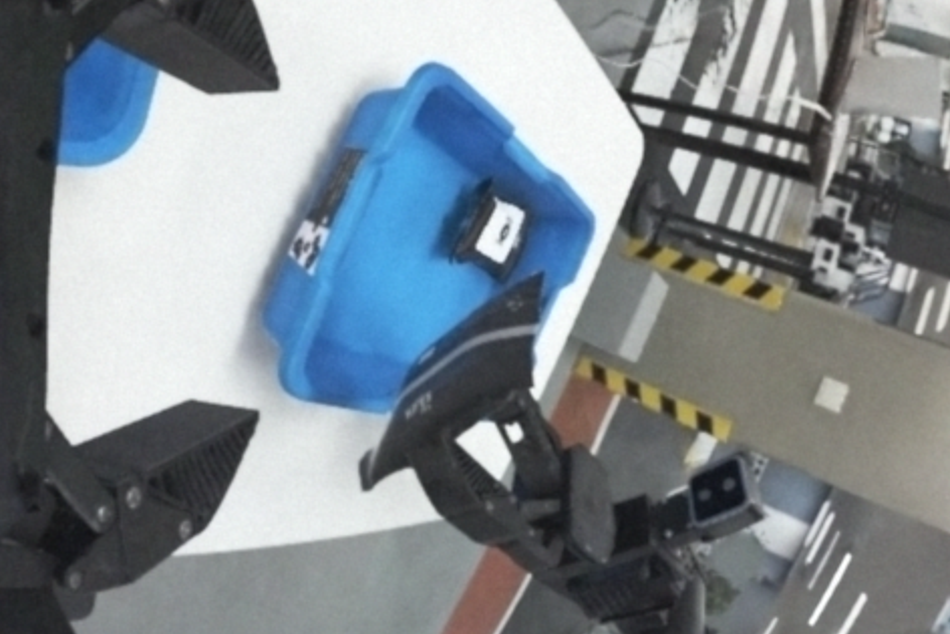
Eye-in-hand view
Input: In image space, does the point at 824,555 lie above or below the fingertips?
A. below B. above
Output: A
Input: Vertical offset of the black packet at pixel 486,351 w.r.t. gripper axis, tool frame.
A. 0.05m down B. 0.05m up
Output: A
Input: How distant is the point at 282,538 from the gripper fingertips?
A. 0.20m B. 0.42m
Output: B
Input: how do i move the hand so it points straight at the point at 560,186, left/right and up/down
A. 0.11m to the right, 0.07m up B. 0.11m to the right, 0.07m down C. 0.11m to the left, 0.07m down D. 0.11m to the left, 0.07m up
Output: A
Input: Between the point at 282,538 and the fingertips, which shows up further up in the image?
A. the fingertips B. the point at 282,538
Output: A
